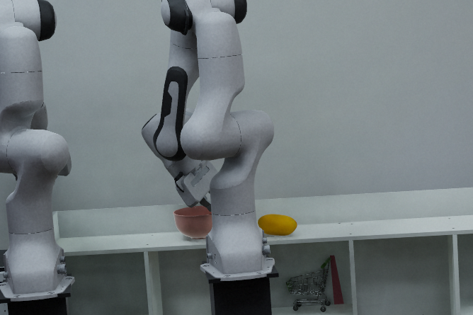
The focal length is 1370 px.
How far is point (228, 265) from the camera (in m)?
3.316
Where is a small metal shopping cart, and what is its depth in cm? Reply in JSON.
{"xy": [326, 303], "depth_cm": 392.9}
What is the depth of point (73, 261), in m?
3.958
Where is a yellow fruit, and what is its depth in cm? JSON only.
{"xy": [276, 224], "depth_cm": 375.6}
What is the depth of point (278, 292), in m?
3.949
